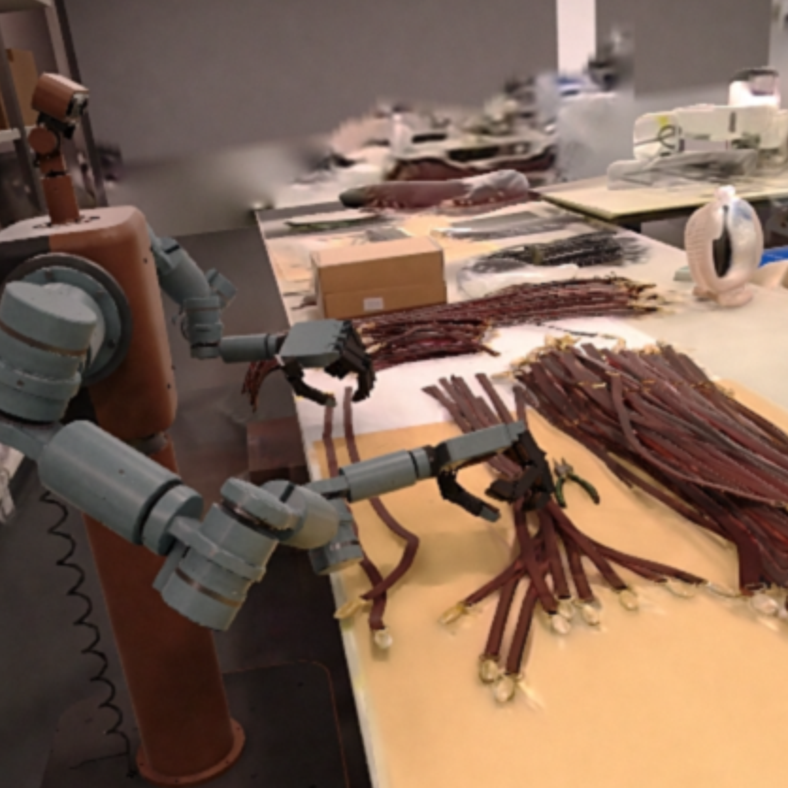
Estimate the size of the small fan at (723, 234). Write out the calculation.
True span ≈ 27.2 cm
Edges: (723, 186), (723, 306)
Apparent span = 306 - 186 = 120 px
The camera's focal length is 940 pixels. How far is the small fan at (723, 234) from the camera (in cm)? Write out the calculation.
Distance = focal length · true span / apparent span = 940 · 27.2 / 120 = 213.1 cm
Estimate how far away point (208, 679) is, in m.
1.550
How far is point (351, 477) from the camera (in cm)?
114.9
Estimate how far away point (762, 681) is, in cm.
92.7
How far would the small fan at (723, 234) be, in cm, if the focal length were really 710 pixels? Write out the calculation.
Distance = focal length · true span / apparent span = 710 · 27.2 / 120 = 160.9 cm
